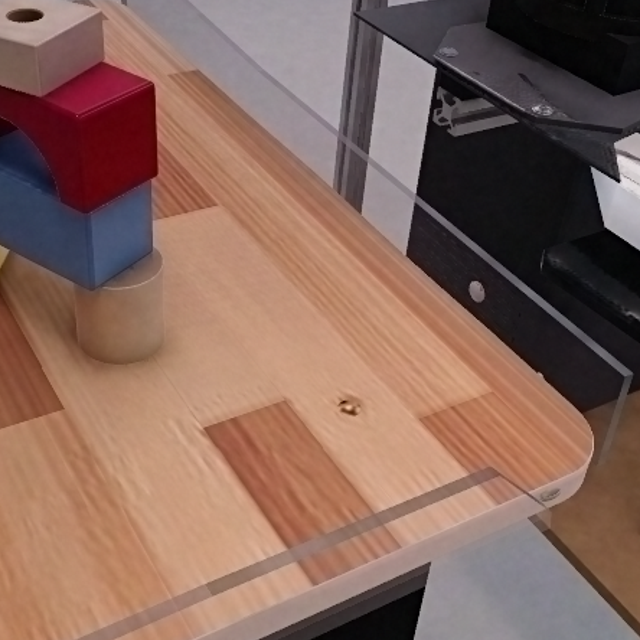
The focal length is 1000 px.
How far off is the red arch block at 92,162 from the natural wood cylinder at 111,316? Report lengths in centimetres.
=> 5.4
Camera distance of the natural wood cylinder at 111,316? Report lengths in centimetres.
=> 29.7
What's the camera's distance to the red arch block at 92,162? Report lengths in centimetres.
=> 26.0
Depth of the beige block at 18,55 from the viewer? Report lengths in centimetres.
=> 25.1
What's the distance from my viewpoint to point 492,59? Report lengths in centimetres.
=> 46.8
